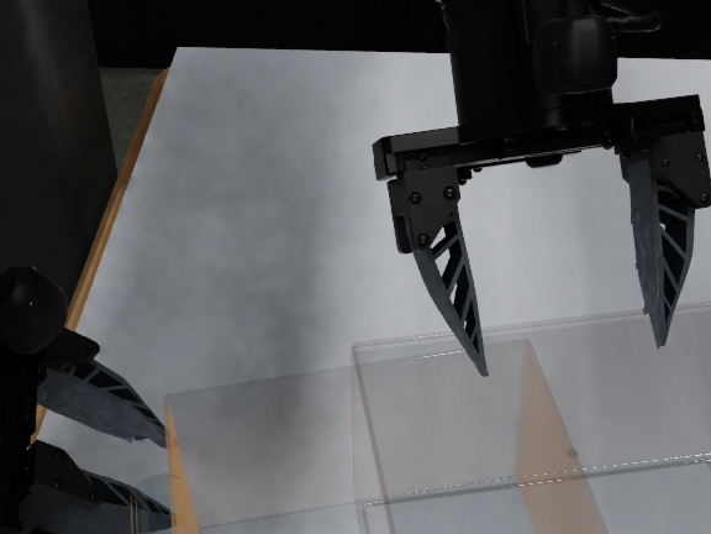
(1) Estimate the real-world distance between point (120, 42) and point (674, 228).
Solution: 179.5 centimetres
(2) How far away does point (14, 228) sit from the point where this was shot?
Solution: 89.5 centimetres
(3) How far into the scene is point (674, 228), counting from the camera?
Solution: 52.0 centimetres
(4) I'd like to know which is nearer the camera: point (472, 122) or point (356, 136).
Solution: point (472, 122)
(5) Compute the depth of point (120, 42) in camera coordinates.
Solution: 217.4 centimetres
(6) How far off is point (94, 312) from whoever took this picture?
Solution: 71.2 centimetres
